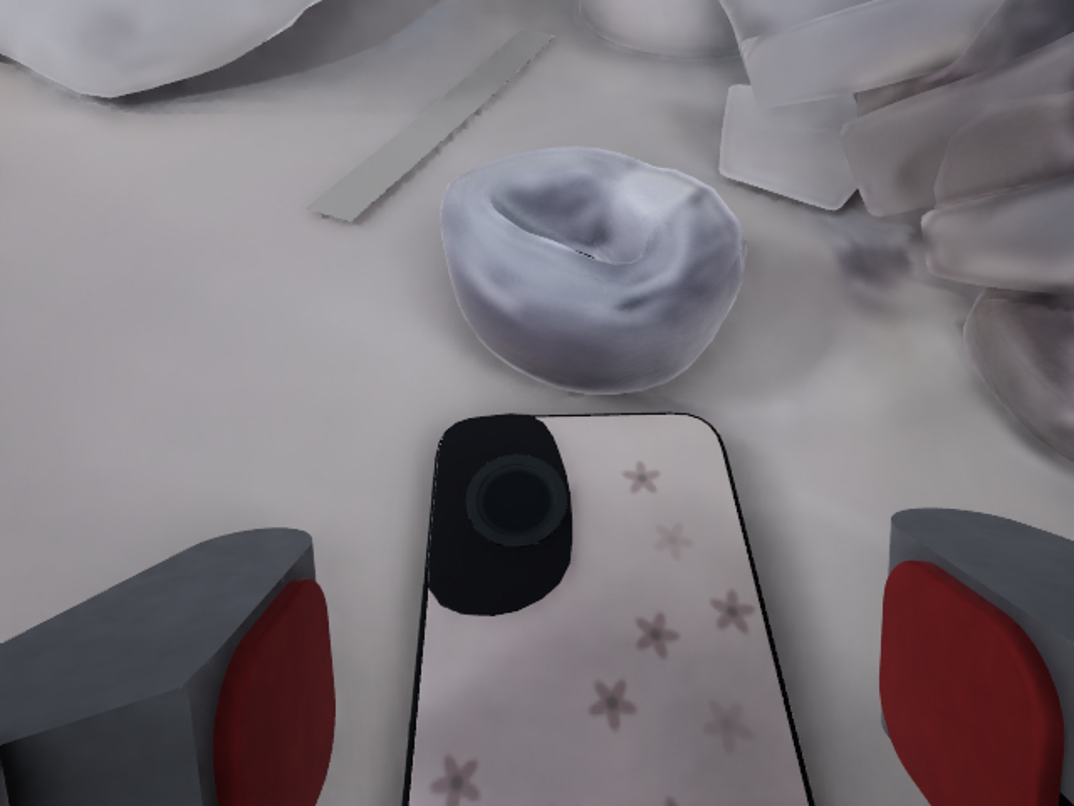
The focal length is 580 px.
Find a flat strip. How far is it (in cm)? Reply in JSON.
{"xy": [398, 162], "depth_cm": 24.9}
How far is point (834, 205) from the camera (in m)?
0.223
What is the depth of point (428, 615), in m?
0.124
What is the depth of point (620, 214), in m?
0.185
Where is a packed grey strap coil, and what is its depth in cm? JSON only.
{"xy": [631, 227], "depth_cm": 18.0}
